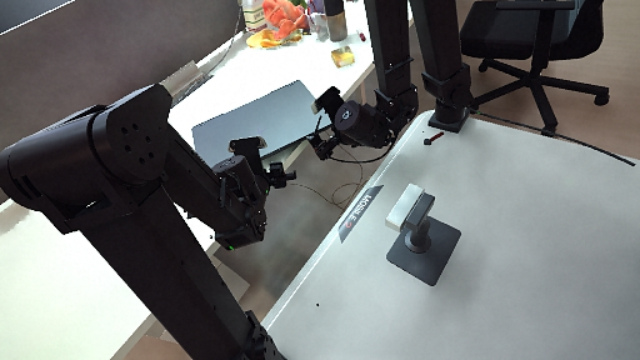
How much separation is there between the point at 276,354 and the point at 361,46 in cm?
92.5

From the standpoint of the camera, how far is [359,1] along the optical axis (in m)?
1.182

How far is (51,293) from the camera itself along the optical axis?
572 mm

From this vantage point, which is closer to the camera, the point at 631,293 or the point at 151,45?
the point at 631,293

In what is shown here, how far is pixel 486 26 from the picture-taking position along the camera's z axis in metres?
1.372

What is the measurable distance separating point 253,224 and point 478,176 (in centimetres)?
42.1

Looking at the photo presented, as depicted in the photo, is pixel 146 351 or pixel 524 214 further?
pixel 146 351

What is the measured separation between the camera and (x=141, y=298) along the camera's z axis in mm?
236

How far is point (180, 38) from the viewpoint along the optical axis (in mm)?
1020

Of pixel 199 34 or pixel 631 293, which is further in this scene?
pixel 199 34

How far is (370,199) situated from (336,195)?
3.133 feet

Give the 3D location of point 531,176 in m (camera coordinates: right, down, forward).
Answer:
(0.384, -0.006, 0.490)

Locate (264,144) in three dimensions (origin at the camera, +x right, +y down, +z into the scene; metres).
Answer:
(-0.111, -0.071, 0.541)

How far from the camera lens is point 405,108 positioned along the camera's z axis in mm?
494

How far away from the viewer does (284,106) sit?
0.762m

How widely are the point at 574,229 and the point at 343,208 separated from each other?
3.434 feet

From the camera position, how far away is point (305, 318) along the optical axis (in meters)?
0.427
